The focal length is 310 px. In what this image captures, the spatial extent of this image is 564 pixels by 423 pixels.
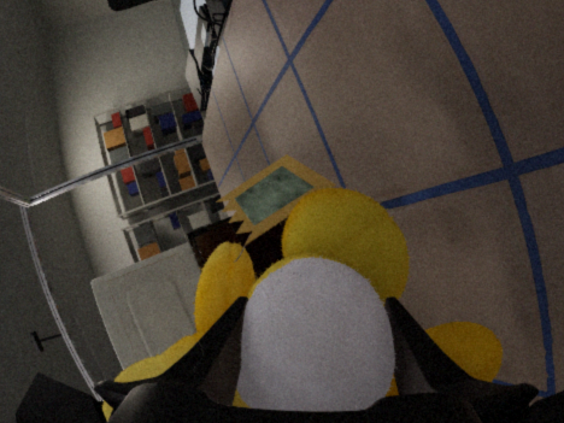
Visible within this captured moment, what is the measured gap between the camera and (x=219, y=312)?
0.567 feet

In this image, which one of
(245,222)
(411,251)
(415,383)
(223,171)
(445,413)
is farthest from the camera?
(223,171)

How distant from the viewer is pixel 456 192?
24.1cm

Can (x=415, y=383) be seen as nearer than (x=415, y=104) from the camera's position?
Yes

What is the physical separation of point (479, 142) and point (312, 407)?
8.53 inches

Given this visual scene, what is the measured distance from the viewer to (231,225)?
660 millimetres

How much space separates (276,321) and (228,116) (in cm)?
76.8

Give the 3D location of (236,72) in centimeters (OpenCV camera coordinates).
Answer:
(-10.6, -30.4, 63.4)

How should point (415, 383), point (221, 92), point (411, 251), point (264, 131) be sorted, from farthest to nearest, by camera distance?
point (221, 92) → point (264, 131) → point (411, 251) → point (415, 383)

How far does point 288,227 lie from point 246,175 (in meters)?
0.672

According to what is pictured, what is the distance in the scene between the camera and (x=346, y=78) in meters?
0.320

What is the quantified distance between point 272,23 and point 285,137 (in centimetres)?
19.6

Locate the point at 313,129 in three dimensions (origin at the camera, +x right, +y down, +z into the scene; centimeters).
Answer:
(4.4, -11.6, 42.7)

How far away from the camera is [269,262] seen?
64.1 centimetres

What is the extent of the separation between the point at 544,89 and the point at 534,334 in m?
0.211

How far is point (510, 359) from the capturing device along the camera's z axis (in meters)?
0.230

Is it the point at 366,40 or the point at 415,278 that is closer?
the point at 366,40

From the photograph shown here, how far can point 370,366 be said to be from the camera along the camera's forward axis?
10.1cm

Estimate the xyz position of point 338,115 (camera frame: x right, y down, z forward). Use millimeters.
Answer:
(67, -118, 362)

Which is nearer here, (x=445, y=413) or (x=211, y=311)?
(x=445, y=413)

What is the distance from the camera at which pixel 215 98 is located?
87.5 cm

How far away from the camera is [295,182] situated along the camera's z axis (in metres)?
0.229

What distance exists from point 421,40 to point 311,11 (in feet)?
0.573
